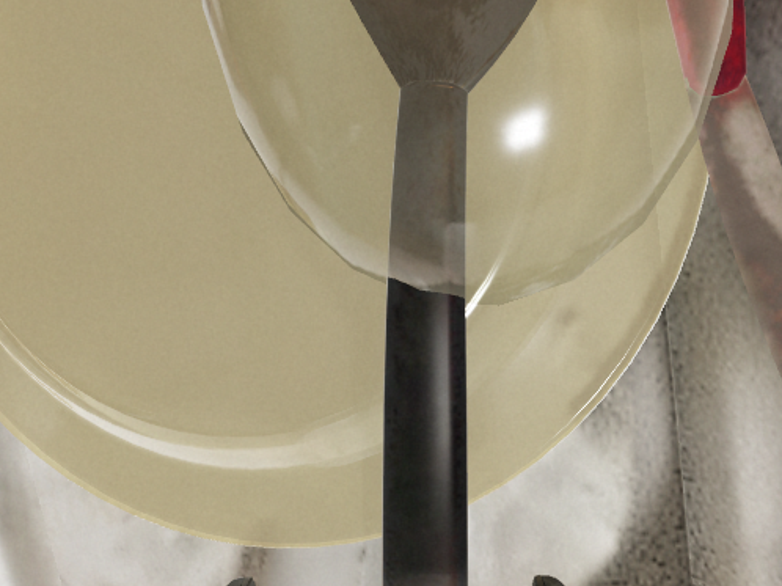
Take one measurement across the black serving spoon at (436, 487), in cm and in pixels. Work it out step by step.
Physical size ≈ 1.9 cm
Opposite edges: (381, 487), (467, 487)
Apparent size = 467 - 381 = 86 px
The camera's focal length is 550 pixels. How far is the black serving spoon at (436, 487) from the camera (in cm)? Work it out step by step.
Distance = focal length · physical size / apparent size = 550 · 1.9 / 86 = 12.2 cm
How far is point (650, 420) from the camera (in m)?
0.150
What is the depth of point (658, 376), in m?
0.148
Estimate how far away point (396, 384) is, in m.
0.118
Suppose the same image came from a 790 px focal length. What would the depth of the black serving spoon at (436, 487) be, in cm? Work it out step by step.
Distance = focal length · physical size / apparent size = 790 · 1.9 / 86 = 17.5 cm
